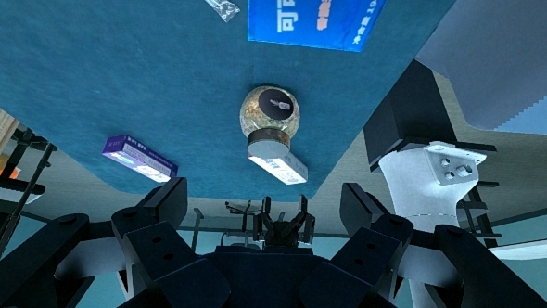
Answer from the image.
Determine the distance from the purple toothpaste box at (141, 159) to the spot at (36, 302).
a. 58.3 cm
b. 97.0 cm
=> a
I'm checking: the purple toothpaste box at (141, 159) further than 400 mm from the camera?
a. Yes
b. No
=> a
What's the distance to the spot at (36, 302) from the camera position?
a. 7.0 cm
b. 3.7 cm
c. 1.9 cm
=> a
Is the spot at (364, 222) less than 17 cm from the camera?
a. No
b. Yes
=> b
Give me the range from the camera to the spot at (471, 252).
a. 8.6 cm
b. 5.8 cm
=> a
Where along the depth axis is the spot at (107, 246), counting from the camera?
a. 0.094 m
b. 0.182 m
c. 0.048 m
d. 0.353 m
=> a
